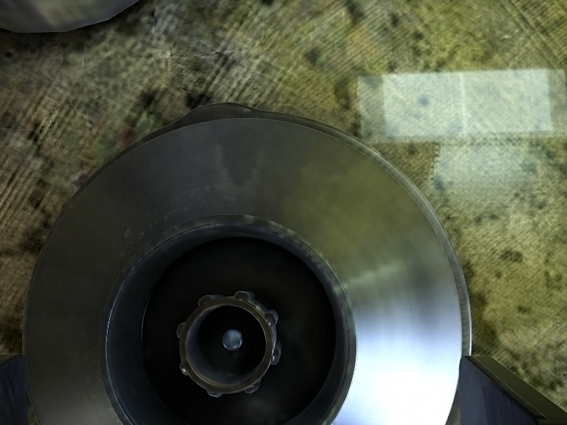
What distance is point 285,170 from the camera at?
160 mm

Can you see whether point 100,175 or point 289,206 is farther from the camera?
point 100,175

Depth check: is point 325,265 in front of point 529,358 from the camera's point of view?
yes

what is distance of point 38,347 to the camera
166 mm

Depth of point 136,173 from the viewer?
169 mm

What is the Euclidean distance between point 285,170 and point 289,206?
15 mm

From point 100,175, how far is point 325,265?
82 mm

